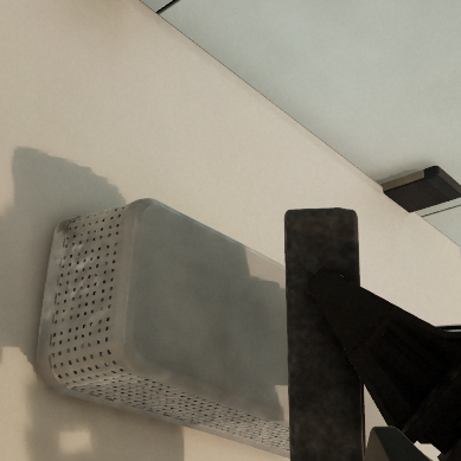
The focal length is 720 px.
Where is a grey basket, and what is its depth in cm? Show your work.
Pixel: (230, 328)
Endpoints: (151, 416), (206, 225)
Apparent size = sqrt((206 - 151)^2 + (416 - 225)^2) = 199 px
Real size: about 10.9 cm
Depth = focal length * real size / apparent size = 720 * 10.9 / 199 = 39.4 cm
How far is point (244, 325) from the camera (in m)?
0.387
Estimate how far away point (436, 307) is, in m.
0.701
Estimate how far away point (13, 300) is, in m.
0.364
